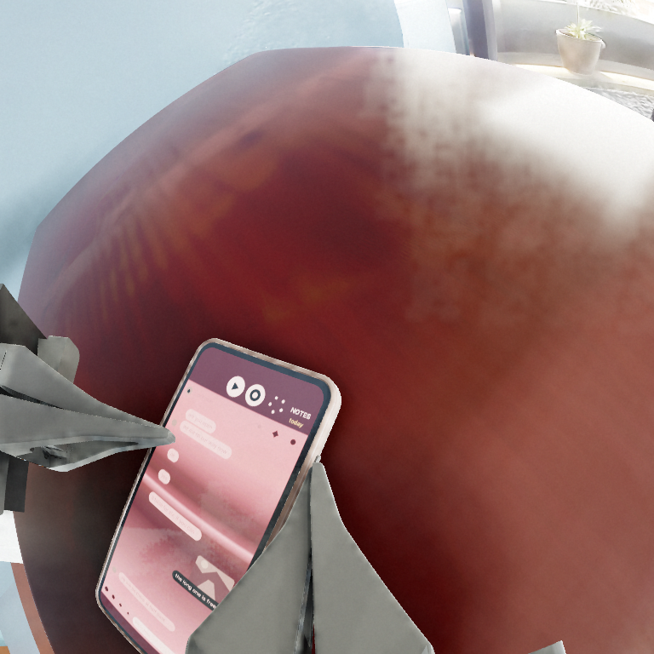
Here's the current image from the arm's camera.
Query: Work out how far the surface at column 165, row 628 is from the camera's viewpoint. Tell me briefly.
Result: Maybe 8.6 centimeters.
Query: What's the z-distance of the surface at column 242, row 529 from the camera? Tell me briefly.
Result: Looks like 10.4 centimeters.
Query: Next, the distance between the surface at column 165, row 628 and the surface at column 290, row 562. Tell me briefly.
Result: 10.2 centimeters
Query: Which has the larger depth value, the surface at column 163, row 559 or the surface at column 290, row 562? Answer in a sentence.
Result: The surface at column 163, row 559 is further.
